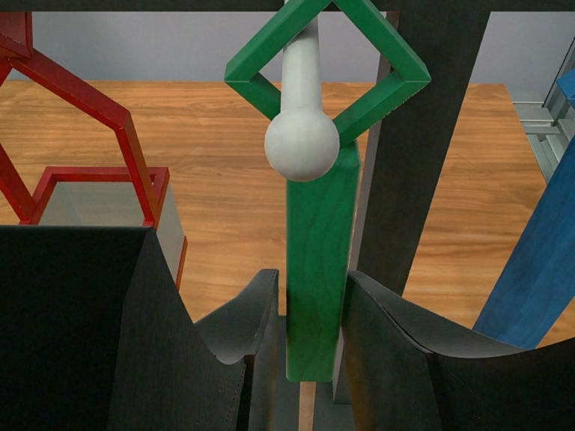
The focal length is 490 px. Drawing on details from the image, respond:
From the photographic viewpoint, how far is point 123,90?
0.510 metres

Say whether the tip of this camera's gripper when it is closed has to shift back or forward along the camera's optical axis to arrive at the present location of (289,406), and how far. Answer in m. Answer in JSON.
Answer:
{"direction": "forward", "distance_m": 0.152}

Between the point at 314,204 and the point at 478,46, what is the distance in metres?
0.057

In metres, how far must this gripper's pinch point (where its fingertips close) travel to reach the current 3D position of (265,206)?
0.273

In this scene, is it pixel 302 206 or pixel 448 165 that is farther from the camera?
pixel 448 165

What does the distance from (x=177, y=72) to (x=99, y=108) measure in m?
0.416

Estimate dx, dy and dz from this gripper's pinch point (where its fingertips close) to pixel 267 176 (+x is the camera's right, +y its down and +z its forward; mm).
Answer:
(-24, -47, 295)

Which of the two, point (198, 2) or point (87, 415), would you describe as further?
point (198, 2)

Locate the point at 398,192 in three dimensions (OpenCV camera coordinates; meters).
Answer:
(0.034, -0.007, 0.151)

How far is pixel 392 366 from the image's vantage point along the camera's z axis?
7.9cm

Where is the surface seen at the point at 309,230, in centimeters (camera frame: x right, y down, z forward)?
(0.5, 0.3, 10.1)

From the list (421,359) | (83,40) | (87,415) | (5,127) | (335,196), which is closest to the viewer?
(87,415)

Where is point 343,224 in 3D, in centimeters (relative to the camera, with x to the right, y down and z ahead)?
(1.1, 0.2, 10.0)

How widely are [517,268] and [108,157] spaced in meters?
0.389

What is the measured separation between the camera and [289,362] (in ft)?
0.453

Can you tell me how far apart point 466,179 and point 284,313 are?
0.201 m

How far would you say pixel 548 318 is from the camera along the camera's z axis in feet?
0.431

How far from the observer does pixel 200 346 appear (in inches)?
1.26

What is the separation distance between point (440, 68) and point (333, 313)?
0.065m

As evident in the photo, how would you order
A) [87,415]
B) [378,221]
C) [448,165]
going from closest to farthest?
1. [87,415]
2. [378,221]
3. [448,165]

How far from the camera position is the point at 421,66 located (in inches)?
3.20

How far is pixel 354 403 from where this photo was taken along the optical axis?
11.6cm

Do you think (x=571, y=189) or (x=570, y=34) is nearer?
(x=571, y=189)

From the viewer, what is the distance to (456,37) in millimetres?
113

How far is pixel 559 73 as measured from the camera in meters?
0.512

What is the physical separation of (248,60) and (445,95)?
0.211ft

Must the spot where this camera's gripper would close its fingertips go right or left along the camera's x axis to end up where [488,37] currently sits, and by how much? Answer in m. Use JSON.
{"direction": "right", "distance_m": 0.191}
